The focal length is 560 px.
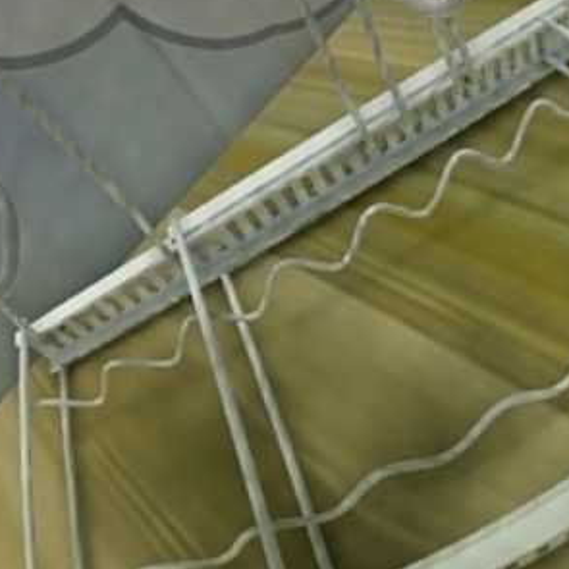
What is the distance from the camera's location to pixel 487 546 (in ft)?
0.417

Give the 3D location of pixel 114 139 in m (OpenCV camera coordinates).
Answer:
(-0.085, -0.075, 0.270)

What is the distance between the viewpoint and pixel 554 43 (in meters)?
0.244

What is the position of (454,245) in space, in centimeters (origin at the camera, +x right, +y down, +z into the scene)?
(7.1, -1.5, 22.6)

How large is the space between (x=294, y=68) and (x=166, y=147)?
0.104 meters

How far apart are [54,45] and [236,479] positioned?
0.208m

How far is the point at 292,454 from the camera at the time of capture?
0.653 feet

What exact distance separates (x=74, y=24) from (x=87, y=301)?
0.438 feet

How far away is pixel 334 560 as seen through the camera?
17.4 cm

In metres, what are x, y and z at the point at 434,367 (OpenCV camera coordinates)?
(0.056, 0.030, 0.201)

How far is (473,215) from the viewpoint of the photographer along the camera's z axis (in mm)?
230

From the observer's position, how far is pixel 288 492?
7.67 inches

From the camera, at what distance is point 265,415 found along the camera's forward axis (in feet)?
0.712

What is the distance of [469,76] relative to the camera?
0.747 ft

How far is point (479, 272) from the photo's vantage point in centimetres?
21.5

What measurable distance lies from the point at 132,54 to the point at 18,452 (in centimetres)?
21.3
